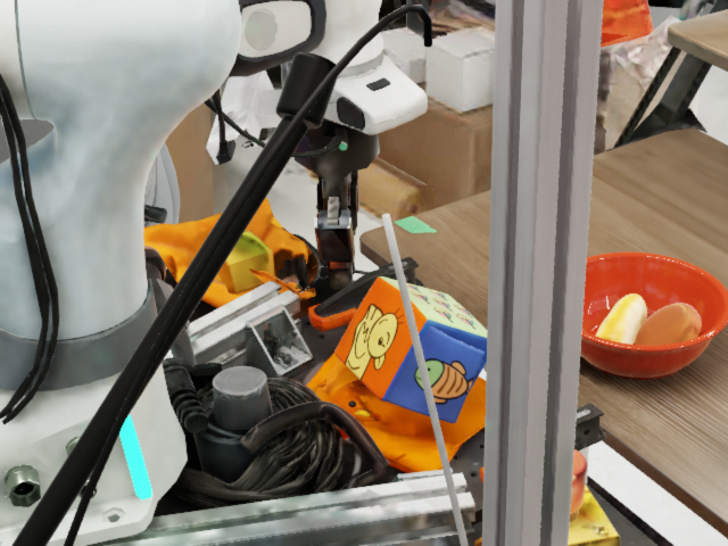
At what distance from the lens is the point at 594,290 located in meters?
1.430

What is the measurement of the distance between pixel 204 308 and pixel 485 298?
0.867 feet

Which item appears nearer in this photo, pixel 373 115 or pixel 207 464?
pixel 207 464

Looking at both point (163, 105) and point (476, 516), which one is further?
point (476, 516)

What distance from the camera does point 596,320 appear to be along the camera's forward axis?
142.5 cm

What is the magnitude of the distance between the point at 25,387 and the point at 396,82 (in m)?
0.444

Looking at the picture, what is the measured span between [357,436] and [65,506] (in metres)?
0.427

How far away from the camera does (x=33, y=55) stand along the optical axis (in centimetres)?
91.4

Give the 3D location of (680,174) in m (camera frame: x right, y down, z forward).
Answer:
(0.340, -0.105, 1.679)

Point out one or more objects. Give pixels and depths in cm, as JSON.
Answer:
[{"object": "coiled black cable", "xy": [291, 419], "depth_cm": 115.7}]

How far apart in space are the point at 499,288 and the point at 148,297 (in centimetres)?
30.1

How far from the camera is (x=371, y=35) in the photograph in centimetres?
74.4

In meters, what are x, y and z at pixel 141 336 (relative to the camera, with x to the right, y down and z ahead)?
(-0.149, 0.042, 1.052)

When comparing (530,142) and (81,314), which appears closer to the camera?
(530,142)

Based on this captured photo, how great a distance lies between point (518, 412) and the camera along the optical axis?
878 millimetres

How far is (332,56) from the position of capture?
128.3cm

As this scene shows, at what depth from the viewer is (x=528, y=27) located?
759mm

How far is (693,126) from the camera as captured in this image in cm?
177.2
